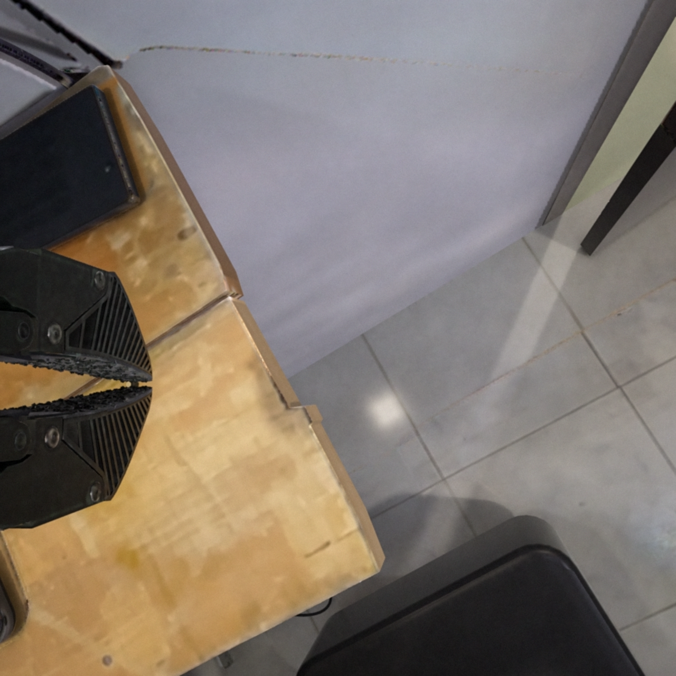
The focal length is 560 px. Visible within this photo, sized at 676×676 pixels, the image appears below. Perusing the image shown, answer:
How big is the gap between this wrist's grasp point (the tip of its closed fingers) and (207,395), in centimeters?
5.8

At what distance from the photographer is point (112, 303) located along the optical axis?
16.0 cm

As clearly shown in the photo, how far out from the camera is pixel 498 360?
51.62 inches

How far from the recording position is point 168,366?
261 millimetres

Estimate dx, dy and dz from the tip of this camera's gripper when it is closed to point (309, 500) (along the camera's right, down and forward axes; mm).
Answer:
(61, 54, 41)

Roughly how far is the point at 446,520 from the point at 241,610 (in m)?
1.14

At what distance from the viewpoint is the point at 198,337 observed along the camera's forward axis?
10.16 inches

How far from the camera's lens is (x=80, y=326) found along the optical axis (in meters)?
0.14

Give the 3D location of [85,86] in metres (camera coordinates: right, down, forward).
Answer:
(-0.127, -0.127, 0.281)

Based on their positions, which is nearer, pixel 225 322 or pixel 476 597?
pixel 225 322

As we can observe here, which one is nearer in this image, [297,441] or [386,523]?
[297,441]

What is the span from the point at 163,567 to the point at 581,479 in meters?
1.19

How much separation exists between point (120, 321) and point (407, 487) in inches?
48.84

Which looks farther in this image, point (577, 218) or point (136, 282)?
point (577, 218)

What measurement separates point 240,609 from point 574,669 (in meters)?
0.92

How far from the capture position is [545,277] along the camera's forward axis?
1.30 metres

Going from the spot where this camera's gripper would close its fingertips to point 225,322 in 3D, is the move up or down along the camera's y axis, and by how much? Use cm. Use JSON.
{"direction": "up", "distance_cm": 2.4}

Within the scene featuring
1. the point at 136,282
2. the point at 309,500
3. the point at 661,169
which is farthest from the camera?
the point at 661,169

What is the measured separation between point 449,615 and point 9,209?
963mm

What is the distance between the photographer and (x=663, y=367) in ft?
4.05

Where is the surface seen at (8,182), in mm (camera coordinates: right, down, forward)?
(-164, -77, 278)

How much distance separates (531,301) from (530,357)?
0.13 m

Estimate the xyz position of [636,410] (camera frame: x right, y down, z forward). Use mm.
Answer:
(664, 160, 1237)

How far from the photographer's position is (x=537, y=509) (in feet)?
4.14

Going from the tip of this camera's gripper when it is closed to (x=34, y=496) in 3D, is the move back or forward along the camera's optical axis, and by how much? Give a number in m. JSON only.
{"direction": "back", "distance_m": 0.078}

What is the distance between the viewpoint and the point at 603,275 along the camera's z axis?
127.8 centimetres

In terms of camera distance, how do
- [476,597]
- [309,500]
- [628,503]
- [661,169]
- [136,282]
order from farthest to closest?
[628,503] → [476,597] → [661,169] → [136,282] → [309,500]
